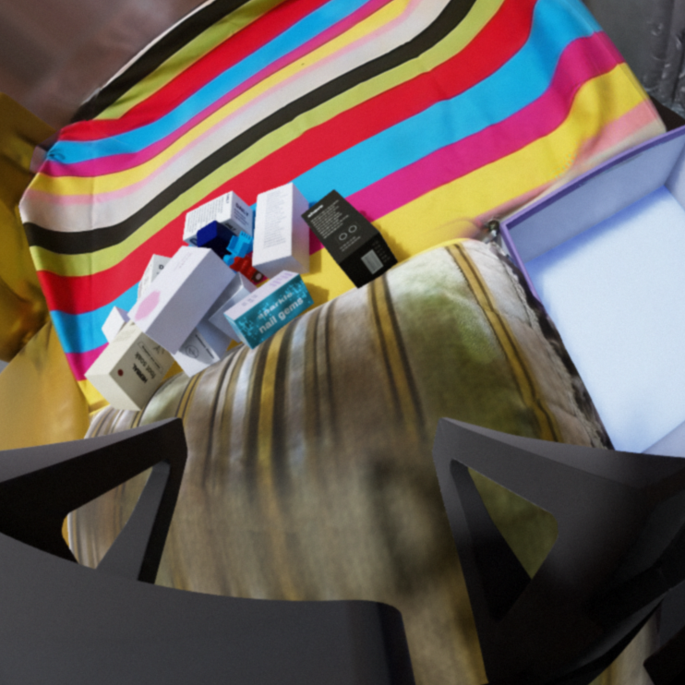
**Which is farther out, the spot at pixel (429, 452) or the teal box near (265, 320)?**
teal box near (265, 320)

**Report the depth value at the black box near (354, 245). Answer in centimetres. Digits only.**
25.0

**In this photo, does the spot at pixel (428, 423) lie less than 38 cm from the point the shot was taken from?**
Yes

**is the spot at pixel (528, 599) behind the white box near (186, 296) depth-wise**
No

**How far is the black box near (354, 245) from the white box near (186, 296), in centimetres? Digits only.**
13.7

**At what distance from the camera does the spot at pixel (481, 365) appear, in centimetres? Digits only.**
18.2

